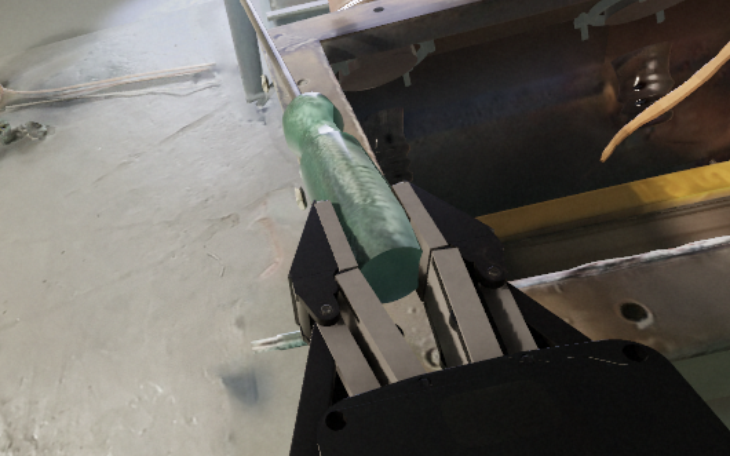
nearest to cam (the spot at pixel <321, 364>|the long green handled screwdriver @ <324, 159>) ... The spot at pixel <321, 364>.
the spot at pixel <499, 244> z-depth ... 0.161 m.
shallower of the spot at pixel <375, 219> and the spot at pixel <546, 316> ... The spot at pixel <546, 316>.
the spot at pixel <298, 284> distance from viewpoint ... 0.147 m.
